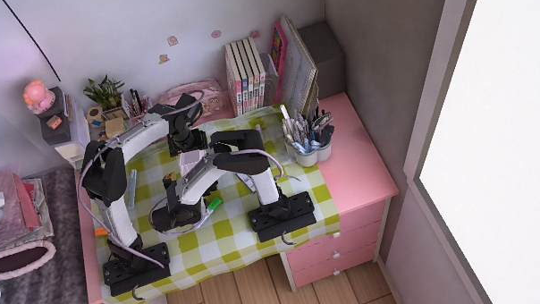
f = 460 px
depth from camera for the book at (x=260, y=67)
Report lengths in feet.
4.7 feet

depth from camera for the leaning papers at (x=292, y=54)
Report lengths in feet.
4.6 feet

depth from camera for the green plant at (x=115, y=109)
Report lengths in feet.
4.9 feet

depth from camera for the desk drawer at (x=365, y=237)
Report lengths in feet.
5.7 feet

